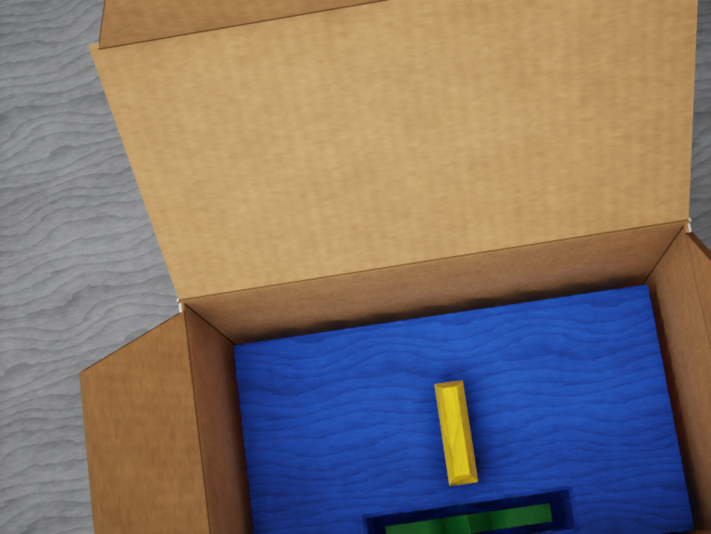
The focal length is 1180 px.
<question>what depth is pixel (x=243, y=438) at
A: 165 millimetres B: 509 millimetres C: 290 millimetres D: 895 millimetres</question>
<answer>B</answer>
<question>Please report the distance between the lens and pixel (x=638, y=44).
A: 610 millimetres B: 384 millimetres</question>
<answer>B</answer>
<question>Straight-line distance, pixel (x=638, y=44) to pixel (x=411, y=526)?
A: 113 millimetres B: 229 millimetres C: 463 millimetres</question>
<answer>B</answer>
